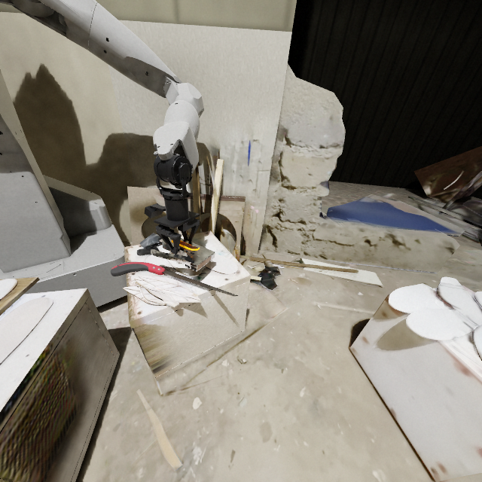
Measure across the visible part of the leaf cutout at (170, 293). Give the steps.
Physical size ≈ 16.0 cm
Edges: (138, 284), (197, 302)
Size in pixels = √((197 − 138)² + (302 − 284)²) = 62 px
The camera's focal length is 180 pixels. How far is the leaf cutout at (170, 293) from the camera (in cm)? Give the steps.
Depth = focal length × physical size / size in pixels = 180 × 16.0 / 62 = 46.5 cm
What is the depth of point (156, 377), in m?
0.540
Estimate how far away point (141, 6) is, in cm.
64.8
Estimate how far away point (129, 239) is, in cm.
117.6
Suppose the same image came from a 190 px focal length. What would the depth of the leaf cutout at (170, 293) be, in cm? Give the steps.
Depth = focal length × physical size / size in pixels = 190 × 16.0 / 62 = 49.0 cm
